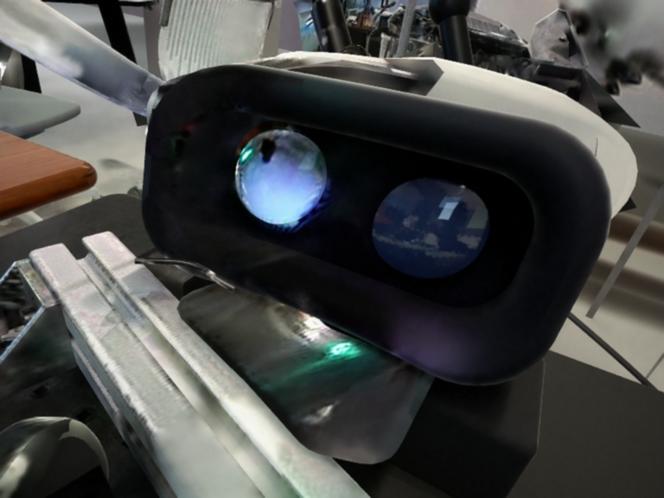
Compute the depth of point (567, 157) in camera coordinates.
Approximately 11.2 cm.
Point (435, 433) is how far from the camera?
I'd estimate 16.8 cm.
So how far away from us is point (199, 183) in this picture?
17.4 cm from the camera.
the camera and point (352, 257) less than 8 cm apart? Answer yes or no.
No
How far from point (352, 257) is point (567, 157)?
Straight line: 8.7 cm.
please estimate depth for point (316, 483)
Looks like 12.7 cm.
